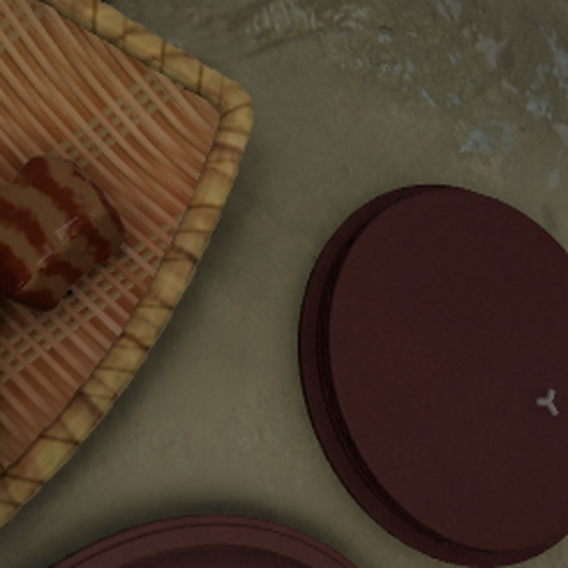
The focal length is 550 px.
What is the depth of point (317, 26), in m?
0.219
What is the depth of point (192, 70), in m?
0.142
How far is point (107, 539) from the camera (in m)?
0.138
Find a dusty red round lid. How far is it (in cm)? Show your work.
Pixel: (428, 405)
Edges: (459, 187), (459, 565)
Size in pixels = 565 - 187 = 378 px
Actual size ≈ 13.7 cm
Depth = focal length * actual size / size in pixels = 550 * 13.7 / 378 = 19.9 cm
